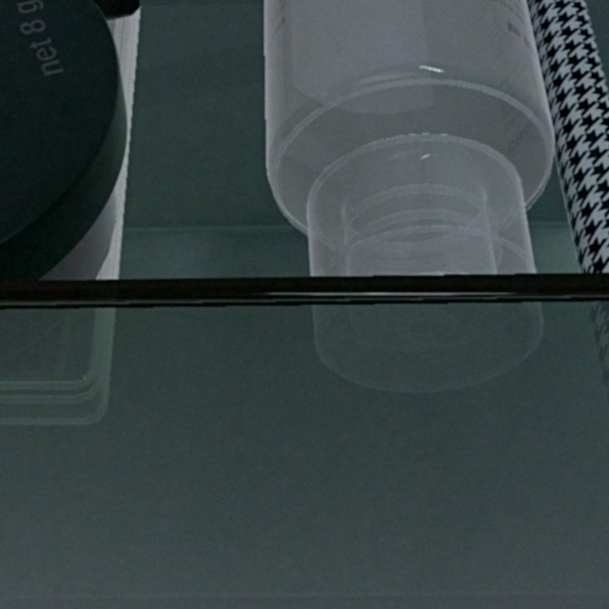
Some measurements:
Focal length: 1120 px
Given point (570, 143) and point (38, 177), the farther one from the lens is point (570, 143).
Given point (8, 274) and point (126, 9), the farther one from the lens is point (126, 9).
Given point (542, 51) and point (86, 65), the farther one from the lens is point (542, 51).
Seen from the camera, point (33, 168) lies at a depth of 0.127 m.
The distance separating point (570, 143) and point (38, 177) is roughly 0.086 m.
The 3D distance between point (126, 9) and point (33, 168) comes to 0.058 m.
